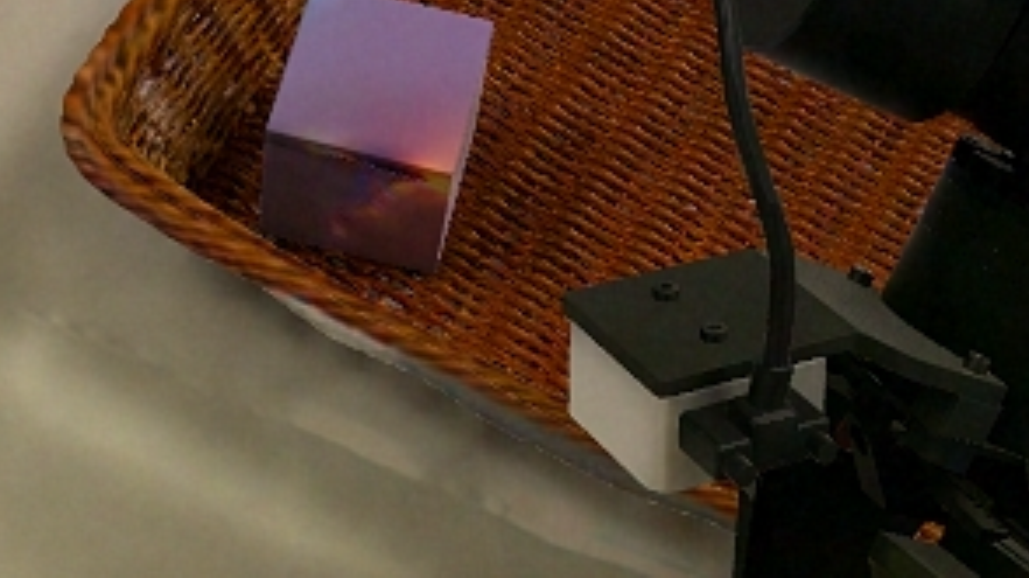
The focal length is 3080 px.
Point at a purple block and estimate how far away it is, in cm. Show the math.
Pixel: (330, 176)
Edges: (340, 251), (401, 0)
Size in the image = sqrt((401 - 340)^2 + (251 - 0)^2) = 258 px
Actual size: about 8.1 cm
Depth = focal length * actual size / size in the image = 3080 * 8.1 / 258 = 96.7 cm
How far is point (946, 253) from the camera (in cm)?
66.5
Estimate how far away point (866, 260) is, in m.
0.991
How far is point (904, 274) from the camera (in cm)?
67.5
